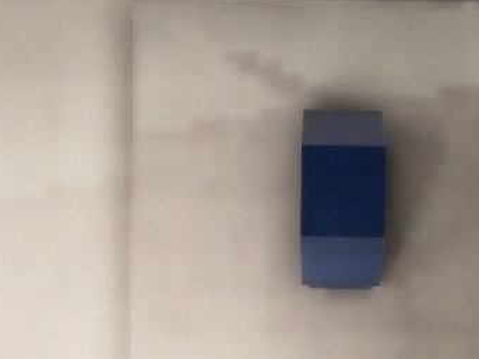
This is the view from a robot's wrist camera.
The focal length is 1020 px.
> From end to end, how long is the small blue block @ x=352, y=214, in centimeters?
2.0
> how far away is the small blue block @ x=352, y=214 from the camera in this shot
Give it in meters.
0.105
